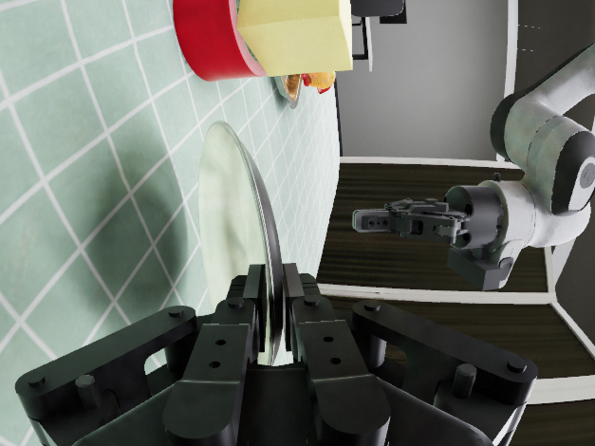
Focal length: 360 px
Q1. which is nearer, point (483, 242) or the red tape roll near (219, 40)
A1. red tape roll near (219, 40)

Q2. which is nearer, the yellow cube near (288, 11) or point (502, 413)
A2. point (502, 413)

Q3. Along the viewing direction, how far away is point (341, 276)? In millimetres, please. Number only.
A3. 1226

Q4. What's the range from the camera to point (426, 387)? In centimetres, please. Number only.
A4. 8.6

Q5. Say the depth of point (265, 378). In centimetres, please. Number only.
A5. 7.6

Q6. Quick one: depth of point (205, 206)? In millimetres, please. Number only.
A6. 237

